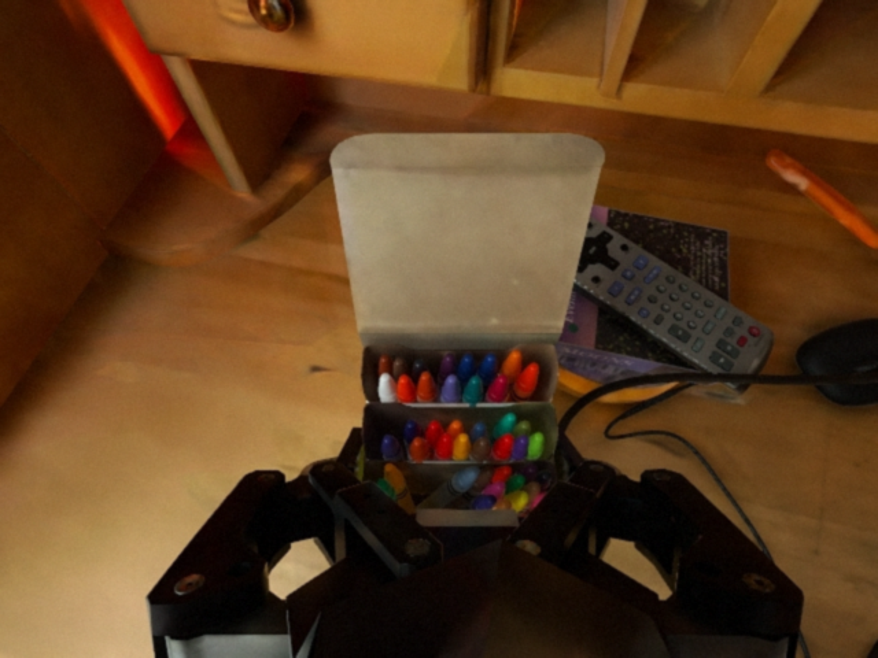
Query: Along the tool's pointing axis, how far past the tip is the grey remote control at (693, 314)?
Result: 7.0 cm
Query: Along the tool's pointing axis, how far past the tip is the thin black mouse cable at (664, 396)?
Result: 10.7 cm
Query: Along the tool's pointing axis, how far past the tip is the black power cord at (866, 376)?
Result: 2.9 cm
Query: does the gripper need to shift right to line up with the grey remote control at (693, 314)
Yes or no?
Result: yes
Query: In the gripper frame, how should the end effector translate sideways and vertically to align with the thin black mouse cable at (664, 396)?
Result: 14.8 cm right; 1.6 cm down
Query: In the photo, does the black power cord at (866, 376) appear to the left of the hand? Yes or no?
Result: no
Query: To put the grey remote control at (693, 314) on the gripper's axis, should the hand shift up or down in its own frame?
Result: up
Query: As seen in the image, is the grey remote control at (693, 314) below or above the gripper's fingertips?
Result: above
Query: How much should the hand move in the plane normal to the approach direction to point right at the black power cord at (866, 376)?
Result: 21.0 cm right; 2.1 cm up
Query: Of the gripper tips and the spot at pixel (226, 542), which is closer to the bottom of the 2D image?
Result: the spot at pixel (226, 542)
